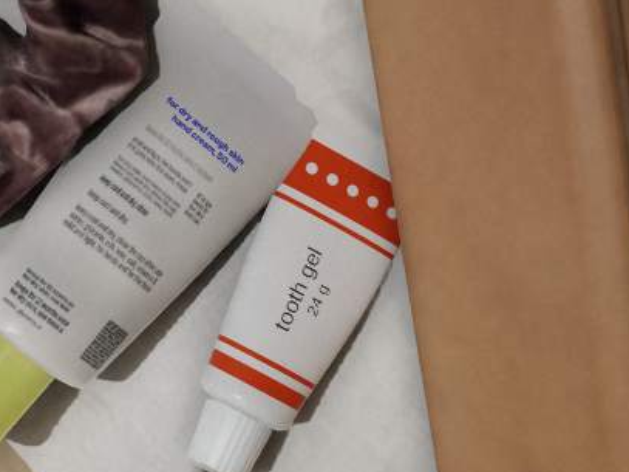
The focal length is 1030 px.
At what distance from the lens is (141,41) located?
0.798ft

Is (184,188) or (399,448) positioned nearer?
(184,188)

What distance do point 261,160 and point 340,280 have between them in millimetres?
36

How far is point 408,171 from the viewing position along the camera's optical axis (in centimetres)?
26.0

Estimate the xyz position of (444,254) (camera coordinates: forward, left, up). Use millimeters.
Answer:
(256, -30, -4)

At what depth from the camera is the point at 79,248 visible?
23.5 centimetres

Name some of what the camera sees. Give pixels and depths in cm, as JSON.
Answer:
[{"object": "brown case", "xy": [544, 28], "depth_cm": 21.3}]

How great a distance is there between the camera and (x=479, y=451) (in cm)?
26.1

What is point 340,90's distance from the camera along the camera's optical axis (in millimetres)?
267

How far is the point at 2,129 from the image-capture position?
9.17 inches

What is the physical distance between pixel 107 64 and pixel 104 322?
60 millimetres

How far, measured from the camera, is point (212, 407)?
25.4 centimetres

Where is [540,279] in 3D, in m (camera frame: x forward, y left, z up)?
(0.230, -0.047, -0.009)

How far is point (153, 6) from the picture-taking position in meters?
0.26

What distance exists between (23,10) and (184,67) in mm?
42
